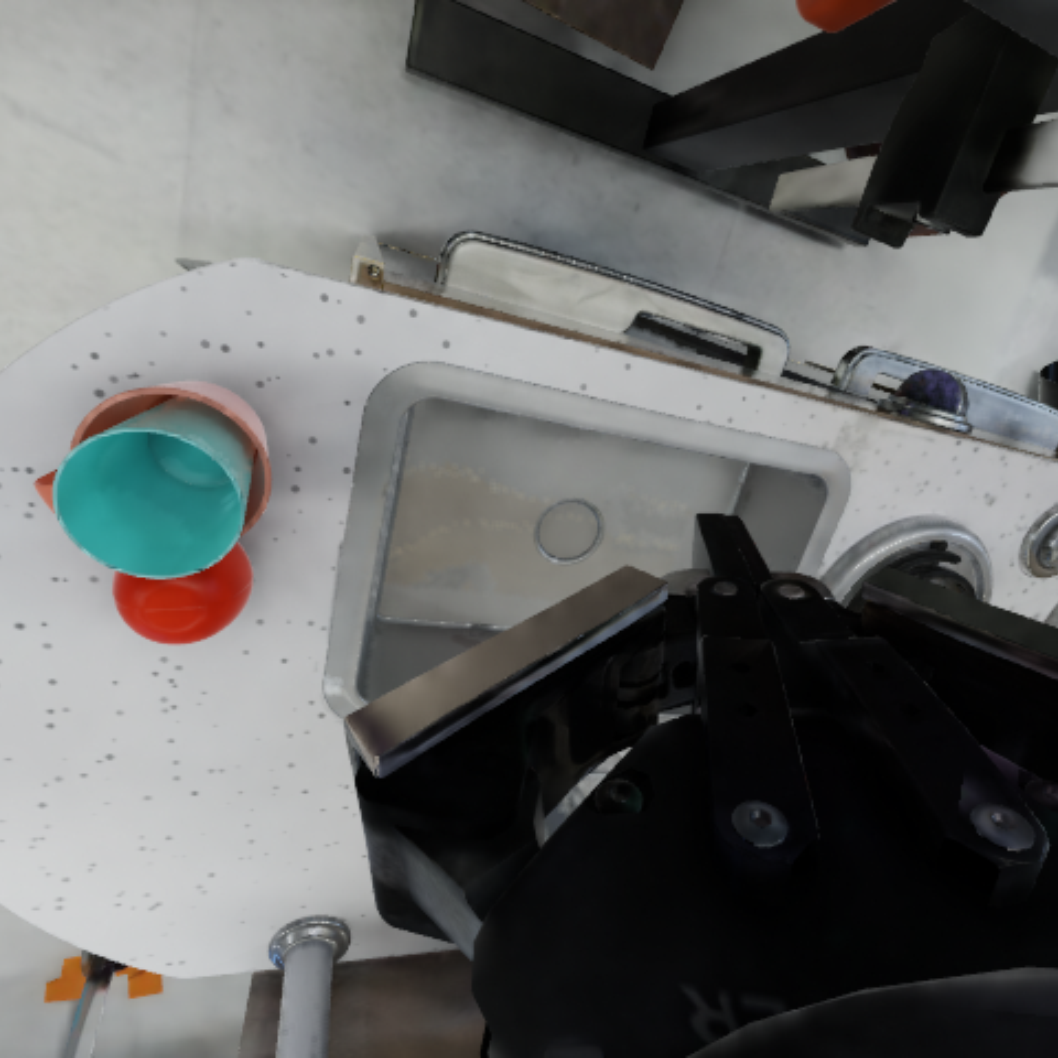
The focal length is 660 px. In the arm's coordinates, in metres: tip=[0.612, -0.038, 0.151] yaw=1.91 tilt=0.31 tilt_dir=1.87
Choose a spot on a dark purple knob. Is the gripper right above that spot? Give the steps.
Dark purple knob: pixel (953, 404)
Going straight down, the gripper lands at: (568, 404)
Error right in the image ≈ 0.252 m
Error up in the image ≈ -0.032 m
Image right, in the arm's axes = (cos(yaw), sin(yaw)) = (cos(1.91), sin(1.91)) = (-0.333, 0.943)
Image up, in the arm's axes = (-sin(yaw), cos(yaw)) = (-0.943, -0.333)
Move = error right × image right + error up × image up = 0.252 × (-0.333, 0.943) + (-0.032) × (-0.943, -0.333) = (-0.054, 0.248) m
Goal = tip + move = (0.612, -0.038) + (-0.054, 0.248) = (0.558, 0.210) m
Length of the move = √((-0.054)² + 0.248²) = 0.254 m
Lined up (within 0.02 m)? 0.254 ≥ 0.02, so no
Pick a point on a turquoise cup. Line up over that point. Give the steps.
Turquoise cup: pixel (197, 488)
Going straight down, the gripper lands at: (568, 404)
Error right in the image ≈ -0.151 m
Error up in the image ≈ -0.019 m
Image right, in the arm's axes = (cos(yaw), sin(yaw)) = (cos(1.91), sin(1.91)) = (-0.333, 0.943)
Image up, in the arm's axes = (-sin(yaw), cos(yaw)) = (-0.943, -0.333)
Move = error right × image right + error up × image up = -0.151 × (-0.333, 0.943) + (-0.019) × (-0.943, -0.333) = (0.068, -0.136) m
Goal = tip + move = (0.612, -0.038) + (0.068, -0.136) = (0.680, -0.174) m
Length of the move = √(0.068² + (-0.136)²) = 0.152 m
Lined up to begin with (within 0.02 m)? 0.152 ≥ 0.02, so no
